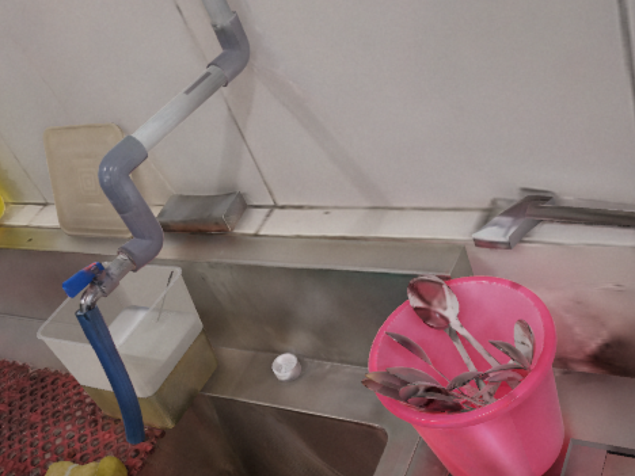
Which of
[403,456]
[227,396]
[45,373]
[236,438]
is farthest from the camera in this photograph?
[45,373]

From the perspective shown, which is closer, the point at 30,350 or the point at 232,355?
the point at 232,355

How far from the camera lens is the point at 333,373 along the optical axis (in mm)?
936

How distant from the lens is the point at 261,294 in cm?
90.6

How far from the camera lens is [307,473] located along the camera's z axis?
1019 mm

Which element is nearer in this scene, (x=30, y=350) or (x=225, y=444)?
(x=225, y=444)

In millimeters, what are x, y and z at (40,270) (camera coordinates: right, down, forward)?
(-389, 46, 1095)

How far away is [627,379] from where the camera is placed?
78.2cm

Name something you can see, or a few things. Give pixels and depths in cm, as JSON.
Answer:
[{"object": "grey block", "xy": [223, 214], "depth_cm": 90.5}, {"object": "steel tap", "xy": [109, 284], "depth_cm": 68.9}]

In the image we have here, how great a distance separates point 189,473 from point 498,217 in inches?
21.52

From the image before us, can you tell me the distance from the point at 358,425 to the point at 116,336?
13.19 inches

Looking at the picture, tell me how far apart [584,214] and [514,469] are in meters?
0.23

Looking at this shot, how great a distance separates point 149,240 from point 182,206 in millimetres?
244

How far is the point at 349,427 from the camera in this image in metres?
0.89

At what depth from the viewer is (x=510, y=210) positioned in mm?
759

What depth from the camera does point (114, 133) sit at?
0.95 meters

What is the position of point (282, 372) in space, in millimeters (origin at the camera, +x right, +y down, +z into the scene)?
(-42, 164, 962)

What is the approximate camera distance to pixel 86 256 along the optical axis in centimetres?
101.2
